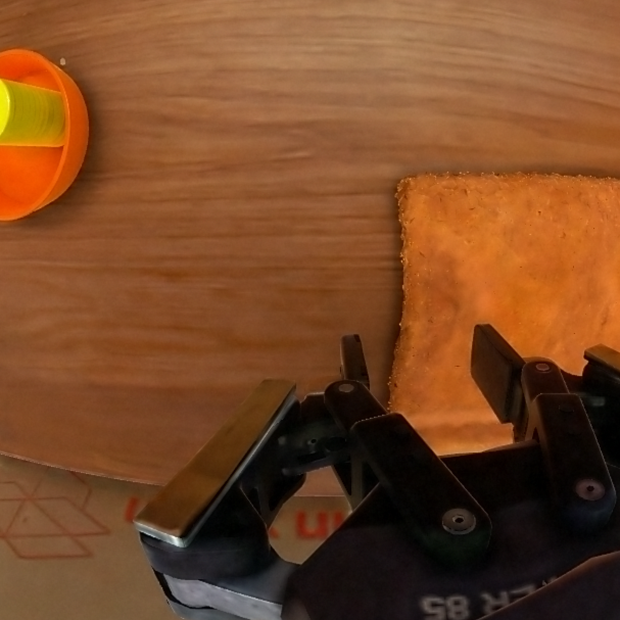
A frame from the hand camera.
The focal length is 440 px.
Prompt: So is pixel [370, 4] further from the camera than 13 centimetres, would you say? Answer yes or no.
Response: Yes.

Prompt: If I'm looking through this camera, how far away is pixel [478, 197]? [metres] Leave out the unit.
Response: 0.200

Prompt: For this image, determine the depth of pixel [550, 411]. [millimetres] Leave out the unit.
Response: 89

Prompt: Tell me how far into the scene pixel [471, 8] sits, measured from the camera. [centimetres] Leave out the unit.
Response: 17.6

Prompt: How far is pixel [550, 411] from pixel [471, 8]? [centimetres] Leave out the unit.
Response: 19.6

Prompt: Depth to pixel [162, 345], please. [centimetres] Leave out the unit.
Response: 23.9

